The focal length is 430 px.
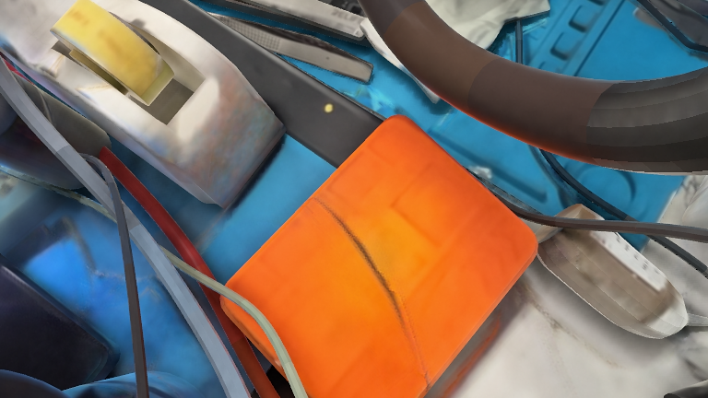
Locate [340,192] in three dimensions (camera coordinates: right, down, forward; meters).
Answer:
(-0.006, -0.003, 0.183)

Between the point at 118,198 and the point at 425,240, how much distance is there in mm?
113

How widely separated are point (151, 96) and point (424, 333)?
5.45 inches

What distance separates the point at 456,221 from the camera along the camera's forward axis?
0.178 m

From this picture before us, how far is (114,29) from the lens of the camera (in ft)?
0.472

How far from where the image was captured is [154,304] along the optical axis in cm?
19.1

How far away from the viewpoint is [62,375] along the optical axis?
176 millimetres

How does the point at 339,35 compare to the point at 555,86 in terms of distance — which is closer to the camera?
the point at 555,86

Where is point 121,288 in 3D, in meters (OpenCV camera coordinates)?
(-0.105, 0.041, 0.194)

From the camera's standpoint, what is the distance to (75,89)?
15.1 centimetres

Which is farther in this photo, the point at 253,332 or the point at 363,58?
the point at 363,58

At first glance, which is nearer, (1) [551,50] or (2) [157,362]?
(2) [157,362]

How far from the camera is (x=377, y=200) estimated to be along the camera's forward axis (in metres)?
0.181

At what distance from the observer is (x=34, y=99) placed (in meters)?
0.166

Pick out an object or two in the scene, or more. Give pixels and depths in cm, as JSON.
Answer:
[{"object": "thin dark cable", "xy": [140, 361], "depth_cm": 10.2}, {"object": "thick dark cable", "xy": [655, 134], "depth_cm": 7.2}]

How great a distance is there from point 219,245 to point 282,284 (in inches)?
1.62

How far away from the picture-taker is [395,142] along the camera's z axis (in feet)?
0.617

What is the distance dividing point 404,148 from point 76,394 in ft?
0.497
